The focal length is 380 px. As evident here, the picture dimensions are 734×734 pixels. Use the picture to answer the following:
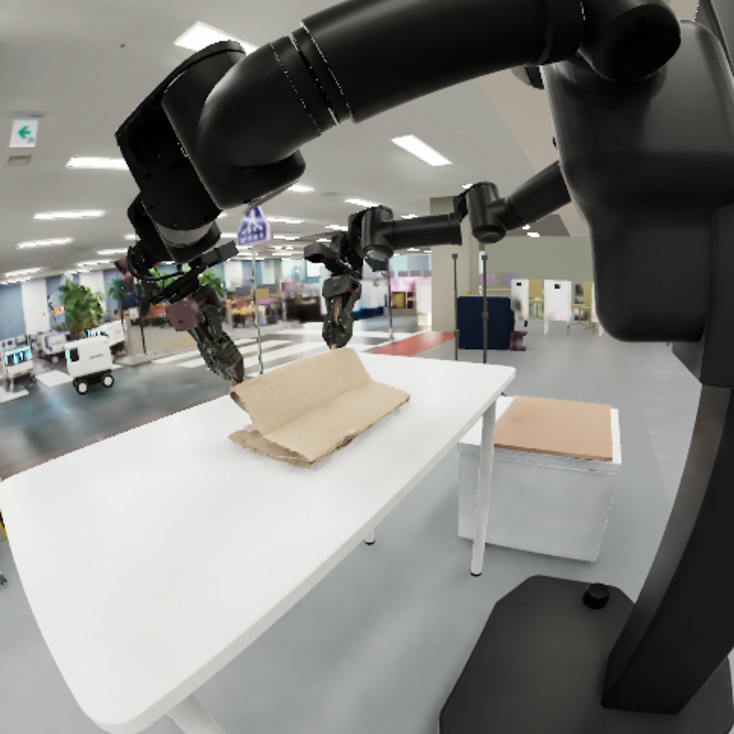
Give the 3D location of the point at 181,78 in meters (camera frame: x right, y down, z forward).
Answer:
(-0.135, -0.199, 0.194)

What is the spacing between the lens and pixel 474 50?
167mm

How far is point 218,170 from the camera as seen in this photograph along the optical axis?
23.0cm

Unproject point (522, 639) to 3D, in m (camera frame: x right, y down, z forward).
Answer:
(0.323, 0.598, 0.642)

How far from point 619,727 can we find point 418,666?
0.637m

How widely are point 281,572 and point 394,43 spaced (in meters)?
0.433

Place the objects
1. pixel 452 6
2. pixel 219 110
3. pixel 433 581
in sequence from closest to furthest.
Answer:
1. pixel 452 6
2. pixel 219 110
3. pixel 433 581

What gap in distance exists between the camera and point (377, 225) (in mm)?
838

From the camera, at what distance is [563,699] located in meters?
0.464

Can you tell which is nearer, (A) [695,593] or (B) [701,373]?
(B) [701,373]

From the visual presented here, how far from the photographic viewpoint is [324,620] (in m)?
1.086

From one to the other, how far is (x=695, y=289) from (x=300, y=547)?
490mm

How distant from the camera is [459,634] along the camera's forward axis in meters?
0.976

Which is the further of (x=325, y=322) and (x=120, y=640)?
(x=325, y=322)

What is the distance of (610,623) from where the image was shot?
612 mm

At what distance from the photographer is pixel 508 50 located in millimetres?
169

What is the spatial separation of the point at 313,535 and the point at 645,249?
464mm

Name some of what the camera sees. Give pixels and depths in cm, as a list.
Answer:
- white box (525,517): 129.1 cm
- brown board (541,429): 135.8 cm
- beige towel (316,388): 72.0 cm
